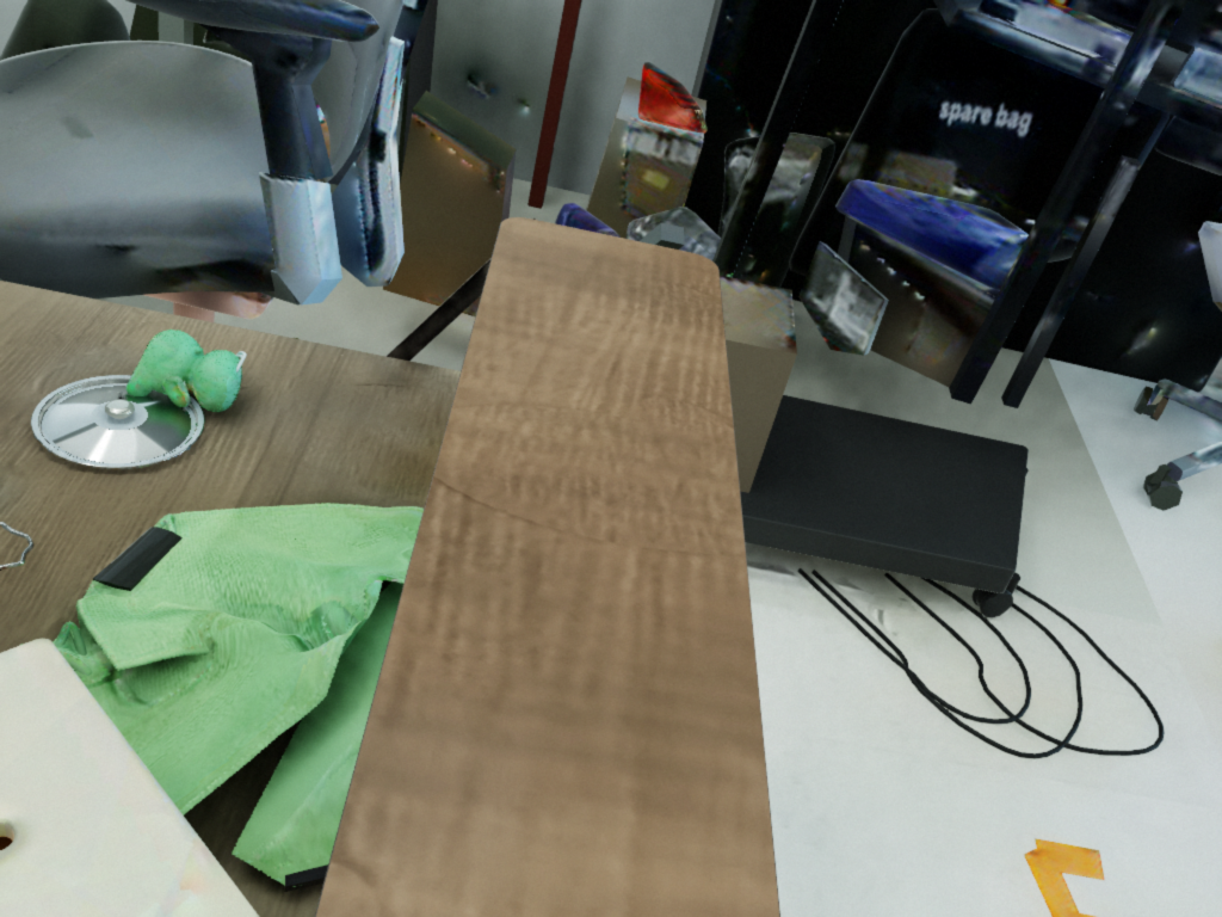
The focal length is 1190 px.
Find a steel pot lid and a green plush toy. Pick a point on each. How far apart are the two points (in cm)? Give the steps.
Steel pot lid: pixel (82, 428), depth ≈ 70.7 cm
Green plush toy: pixel (170, 355), depth ≈ 74.0 cm
Difference across the image ≈ 6.1 cm
Depth difference = 74.0 − 70.7 = 3.3 cm
Total distance = √(difference across the image² + depth difference²) = √(6.1² + 3.3²) = 6.9 cm
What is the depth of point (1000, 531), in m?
1.90
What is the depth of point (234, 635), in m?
0.58
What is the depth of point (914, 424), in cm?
212.6
